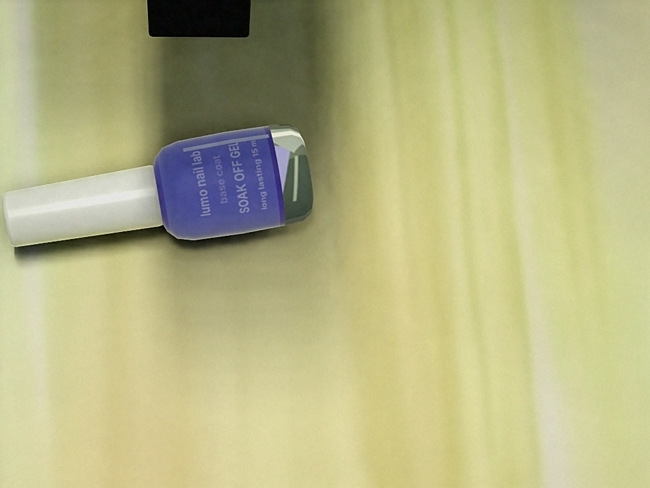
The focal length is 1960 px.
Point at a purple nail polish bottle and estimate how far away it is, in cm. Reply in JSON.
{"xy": [271, 190], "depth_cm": 54.3}
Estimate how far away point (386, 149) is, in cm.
57.6
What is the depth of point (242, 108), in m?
0.576
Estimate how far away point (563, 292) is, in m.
0.569
